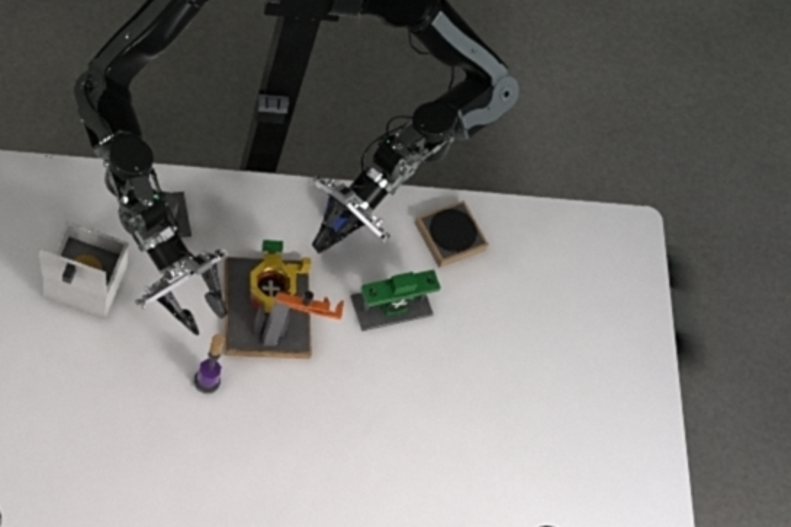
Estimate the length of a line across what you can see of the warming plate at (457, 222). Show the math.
Real size ≈ 10.5 cm
Opposite edges: (438, 209), (464, 258)
Apparent size = √((464 − 438)² + (258 − 209)²) = 55 px
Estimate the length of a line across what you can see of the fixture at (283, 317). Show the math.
Real size ≈ 16.9 cm
Opposite edges: (283, 259), (283, 358)
Apparent size = 358 − 259 = 99 px
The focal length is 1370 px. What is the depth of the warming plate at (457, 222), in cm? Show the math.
Distance = focal length × real size ÷ apparent size = 1370 × 10.5 ÷ 55 = 261.5 cm
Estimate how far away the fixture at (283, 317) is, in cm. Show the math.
Distance = focal length × real size ÷ apparent size = 1370 × 16.9 ÷ 99 = 233.9 cm
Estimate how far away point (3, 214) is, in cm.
242.1
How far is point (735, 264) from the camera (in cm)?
348.5
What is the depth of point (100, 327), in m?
2.369
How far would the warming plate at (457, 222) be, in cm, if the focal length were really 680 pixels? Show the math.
Distance = focal length × real size ÷ apparent size = 680 × 10.5 ÷ 55 = 129.8 cm
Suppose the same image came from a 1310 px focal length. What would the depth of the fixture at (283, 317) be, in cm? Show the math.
Distance = focal length × real size ÷ apparent size = 1310 × 16.9 ÷ 99 = 223.6 cm
